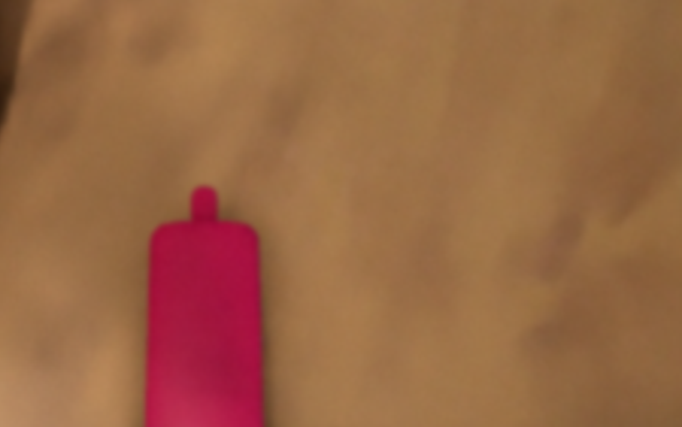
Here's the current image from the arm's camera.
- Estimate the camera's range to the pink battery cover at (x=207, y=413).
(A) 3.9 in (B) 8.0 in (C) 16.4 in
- B
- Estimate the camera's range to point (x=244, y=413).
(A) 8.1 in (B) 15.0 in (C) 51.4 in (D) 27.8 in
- A
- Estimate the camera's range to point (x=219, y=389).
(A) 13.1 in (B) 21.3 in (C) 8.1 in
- C
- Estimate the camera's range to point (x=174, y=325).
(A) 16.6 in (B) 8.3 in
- B
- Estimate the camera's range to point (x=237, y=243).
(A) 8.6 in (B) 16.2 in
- A
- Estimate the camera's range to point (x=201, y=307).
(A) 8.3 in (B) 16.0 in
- A
